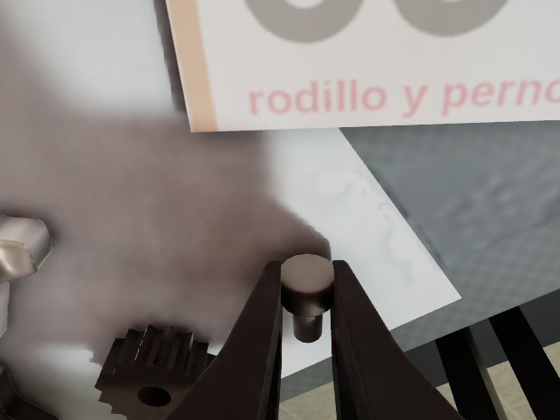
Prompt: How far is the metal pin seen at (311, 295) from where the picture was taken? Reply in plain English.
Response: Measured from the camera, the metal pin seen at (311, 295) is 92 millimeters away.

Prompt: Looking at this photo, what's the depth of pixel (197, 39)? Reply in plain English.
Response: The camera depth at pixel (197, 39) is 73 millimeters.

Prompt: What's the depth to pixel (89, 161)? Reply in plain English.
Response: Relative to the camera, pixel (89, 161) sits at a depth of 96 millimeters.

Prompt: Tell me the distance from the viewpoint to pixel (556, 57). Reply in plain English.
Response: From where the picture was taken, pixel (556, 57) is about 72 millimeters away.

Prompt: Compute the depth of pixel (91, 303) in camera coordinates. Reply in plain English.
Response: Pixel (91, 303) appears at a camera distance of 120 millimeters.

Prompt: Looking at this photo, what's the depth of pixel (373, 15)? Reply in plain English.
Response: The camera's distance to pixel (373, 15) comes out to 70 millimeters.

